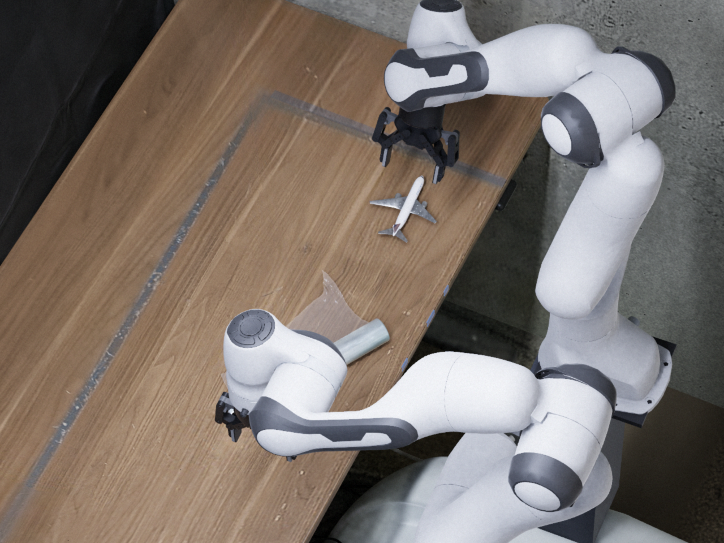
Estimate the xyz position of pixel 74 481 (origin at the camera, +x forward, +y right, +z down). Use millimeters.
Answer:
(4398, -476, 347)

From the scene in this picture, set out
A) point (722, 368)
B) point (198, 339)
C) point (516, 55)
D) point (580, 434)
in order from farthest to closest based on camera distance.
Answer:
point (722, 368)
point (198, 339)
point (516, 55)
point (580, 434)

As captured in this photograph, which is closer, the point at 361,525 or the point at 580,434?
the point at 580,434

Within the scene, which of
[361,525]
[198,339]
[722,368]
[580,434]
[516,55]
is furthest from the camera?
[722,368]

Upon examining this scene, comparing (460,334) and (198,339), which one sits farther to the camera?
(460,334)

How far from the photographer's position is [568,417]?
3635mm

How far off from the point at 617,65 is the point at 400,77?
16.28 inches

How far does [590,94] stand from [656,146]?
0.145 m

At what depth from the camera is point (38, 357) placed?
14.879ft

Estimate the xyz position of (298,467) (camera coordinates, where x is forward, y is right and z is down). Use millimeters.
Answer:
(4398, -105, 325)

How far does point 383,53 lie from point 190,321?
66.7 cm

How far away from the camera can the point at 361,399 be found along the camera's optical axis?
446.7 centimetres

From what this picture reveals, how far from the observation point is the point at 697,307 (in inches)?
203.43

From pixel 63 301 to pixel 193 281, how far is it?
228 mm

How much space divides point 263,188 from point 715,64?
82.5 centimetres

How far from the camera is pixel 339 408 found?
4.459m

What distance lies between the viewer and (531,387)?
3627 millimetres

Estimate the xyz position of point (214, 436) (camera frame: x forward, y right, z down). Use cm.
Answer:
(443.6, -24.6, 27.7)

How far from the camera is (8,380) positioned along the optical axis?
451.1cm

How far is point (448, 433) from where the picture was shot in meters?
5.412

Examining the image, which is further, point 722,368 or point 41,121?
point 722,368

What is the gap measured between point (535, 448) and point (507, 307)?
188.9 centimetres

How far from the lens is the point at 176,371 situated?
450.9 centimetres
